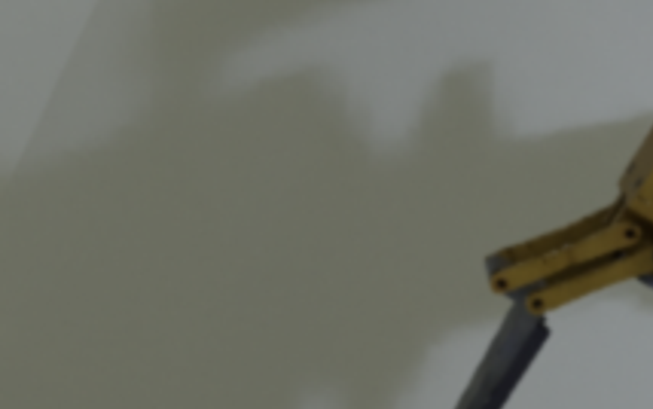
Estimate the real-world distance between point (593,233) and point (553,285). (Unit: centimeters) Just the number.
3.6
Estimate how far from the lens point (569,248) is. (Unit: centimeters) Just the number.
112.2
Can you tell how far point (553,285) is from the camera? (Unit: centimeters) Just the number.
112.8
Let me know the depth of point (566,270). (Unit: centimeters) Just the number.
115.2
